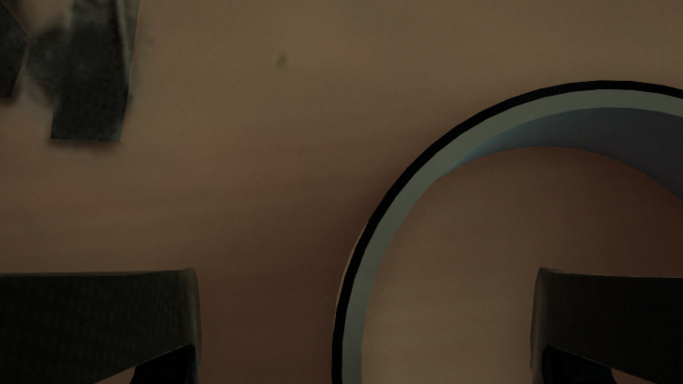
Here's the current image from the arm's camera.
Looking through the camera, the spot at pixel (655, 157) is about 112 millimetres away.
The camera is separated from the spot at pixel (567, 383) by 72 millimetres.
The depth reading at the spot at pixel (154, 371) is 73 millimetres.
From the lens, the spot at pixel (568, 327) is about 67 millimetres away.
